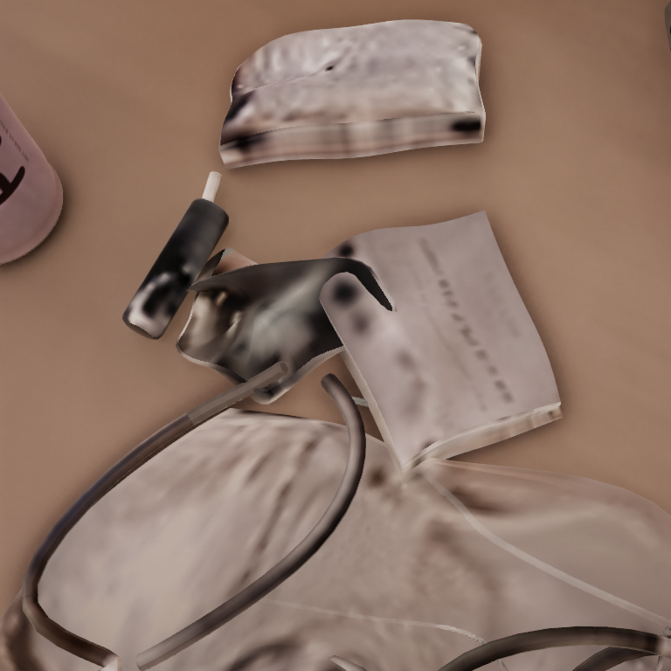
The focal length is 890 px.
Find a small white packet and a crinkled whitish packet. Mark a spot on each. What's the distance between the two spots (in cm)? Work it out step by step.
Small white packet: pixel (476, 389), depth ≈ 35.1 cm
Crinkled whitish packet: pixel (307, 80), depth ≈ 40.5 cm
Gap across the image ≈ 15.4 cm
Depth gap = 40.5 - 35.1 = 5.4 cm
Distance = √(gap across the image² + depth gap²) = √(15.4² + 5.4²) = 16.3 cm
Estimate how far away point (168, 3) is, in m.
0.473
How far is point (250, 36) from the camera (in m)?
0.458
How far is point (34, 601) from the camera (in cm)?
34.6
